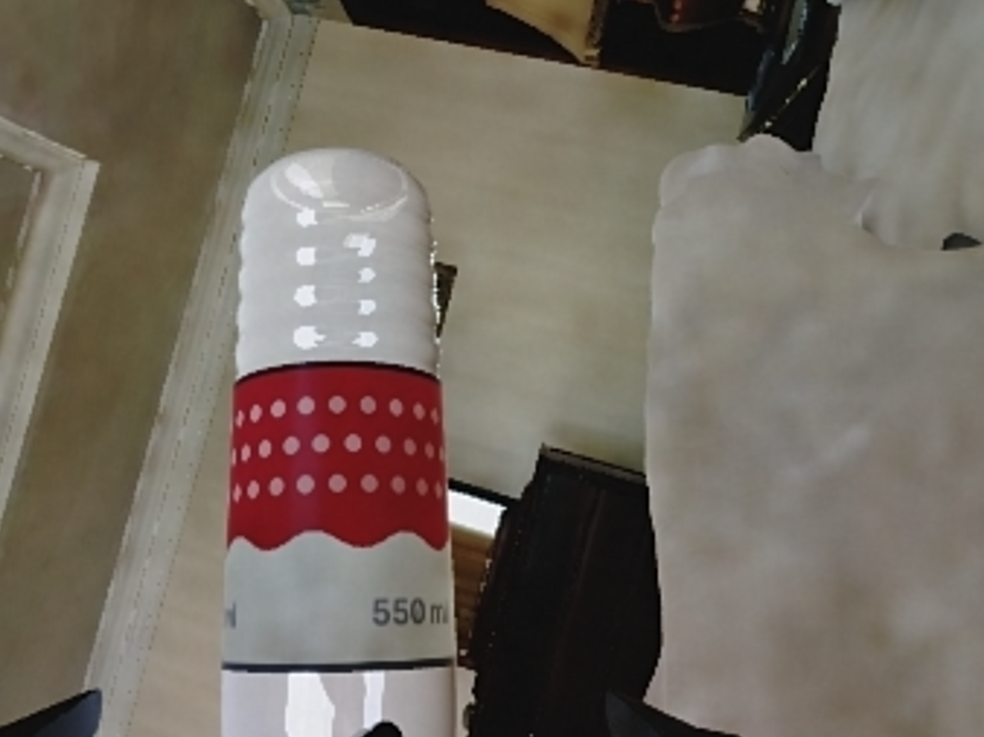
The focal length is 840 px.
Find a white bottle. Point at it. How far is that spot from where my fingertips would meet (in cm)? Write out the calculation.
Where the fingertips would meet: at (355, 679), depth ≈ 17.9 cm
White bottle: at (304, 616), depth ≈ 20.3 cm
Ahead = object depth − fingertip depth = 20.3 − 17.9 = 2.4 cm
Right of the fingertips ≈ -1.3 cm
Down from the fingertips ≈ -0.4 cm
Total distance = √(ahead² + right² + down²) = √(2.4² + (-1.3)² + (-0.4)²) = 2.8 cm
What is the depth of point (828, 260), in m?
0.925
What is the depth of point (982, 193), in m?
0.830
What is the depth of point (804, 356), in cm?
64.9
